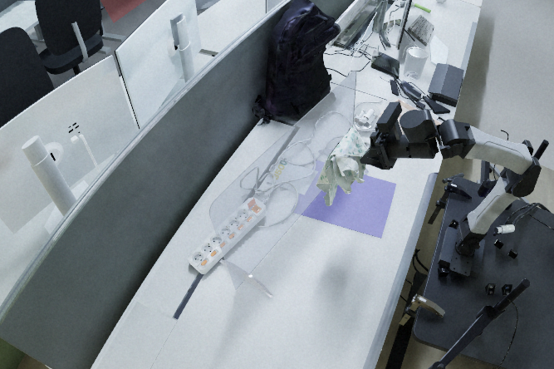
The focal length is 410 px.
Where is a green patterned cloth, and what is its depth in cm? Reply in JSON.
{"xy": [341, 158], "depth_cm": 96.3}
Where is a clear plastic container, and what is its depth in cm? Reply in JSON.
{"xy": [411, 61], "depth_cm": 181.9}
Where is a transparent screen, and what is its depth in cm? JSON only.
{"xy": [298, 162], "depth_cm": 117.9}
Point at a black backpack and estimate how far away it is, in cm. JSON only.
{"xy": [287, 47], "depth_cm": 135.4}
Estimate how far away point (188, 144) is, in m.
1.24
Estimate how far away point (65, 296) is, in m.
0.88
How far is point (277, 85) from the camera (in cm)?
147.2
